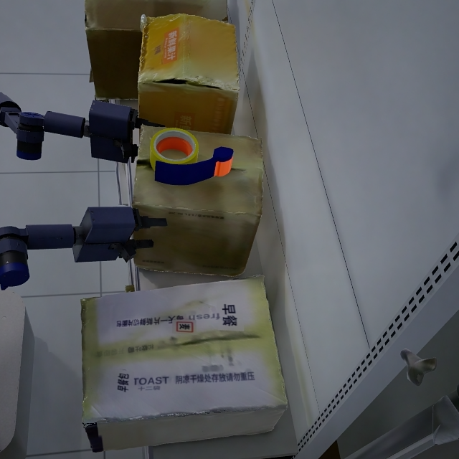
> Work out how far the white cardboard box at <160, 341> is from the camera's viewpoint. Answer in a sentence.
I'd estimate 1.25 metres.
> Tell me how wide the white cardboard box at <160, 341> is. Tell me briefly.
0.37 metres, roughly.
